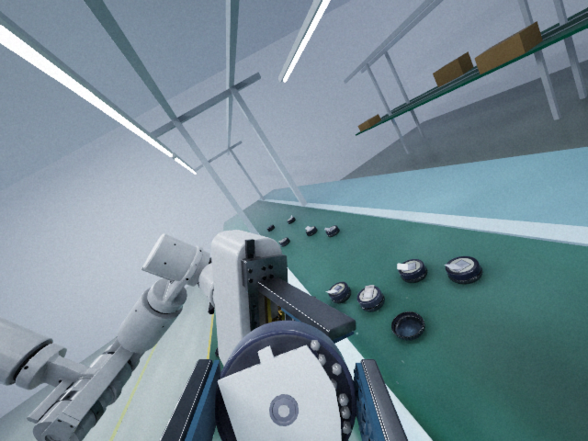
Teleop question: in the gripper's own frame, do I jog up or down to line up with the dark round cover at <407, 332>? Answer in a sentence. In gripper coordinates, pointing straight at the dark round cover at <407, 332> requires the gripper to move down.
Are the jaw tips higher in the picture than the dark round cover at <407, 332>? No.
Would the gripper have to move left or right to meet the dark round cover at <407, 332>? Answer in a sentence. From the hand's current position, the dark round cover at <407, 332> is to the right.
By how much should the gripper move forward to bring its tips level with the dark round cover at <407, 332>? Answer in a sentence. Along the tool axis, the dark round cover at <407, 332> sits beyond the tool tip by 26.3 centimeters.
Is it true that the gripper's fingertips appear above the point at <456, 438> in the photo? Yes.
